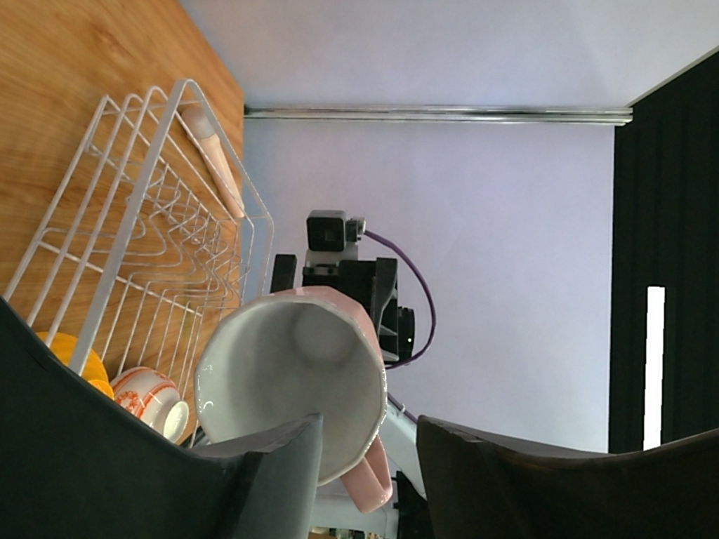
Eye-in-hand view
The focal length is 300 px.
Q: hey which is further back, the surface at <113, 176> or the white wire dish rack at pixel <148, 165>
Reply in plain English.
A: The surface at <113, 176> is further away.
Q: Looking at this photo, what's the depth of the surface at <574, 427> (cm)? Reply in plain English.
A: Maybe 75.7 centimetres.
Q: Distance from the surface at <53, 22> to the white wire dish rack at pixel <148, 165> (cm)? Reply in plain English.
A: They're about 18.2 centimetres apart.
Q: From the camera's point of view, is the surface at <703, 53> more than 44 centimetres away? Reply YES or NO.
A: YES
